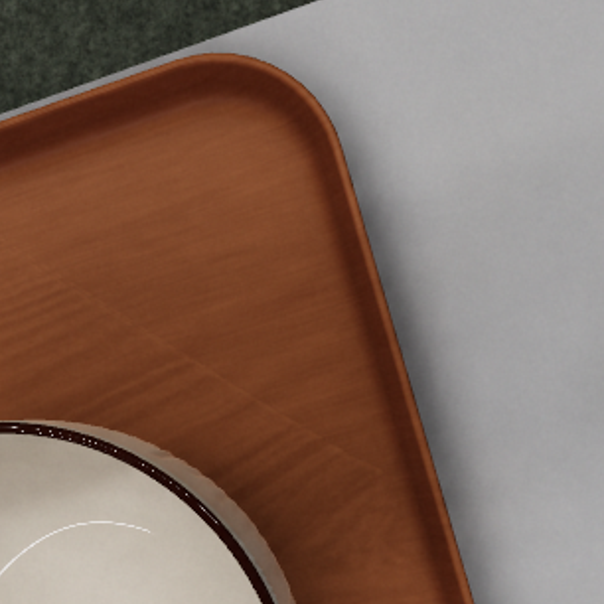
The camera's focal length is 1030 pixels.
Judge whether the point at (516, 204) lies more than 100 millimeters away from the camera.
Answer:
Yes
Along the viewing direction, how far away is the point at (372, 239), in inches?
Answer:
It's roughly 10.2 inches from the lens.
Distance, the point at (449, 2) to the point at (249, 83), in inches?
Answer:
approx 2.1 inches
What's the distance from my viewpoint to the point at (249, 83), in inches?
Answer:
Roughly 10.0 inches.
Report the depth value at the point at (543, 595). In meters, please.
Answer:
The camera is 0.250 meters from the point at (543, 595).
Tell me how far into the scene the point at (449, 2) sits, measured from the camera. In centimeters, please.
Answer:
I'd say 25.7 centimeters.
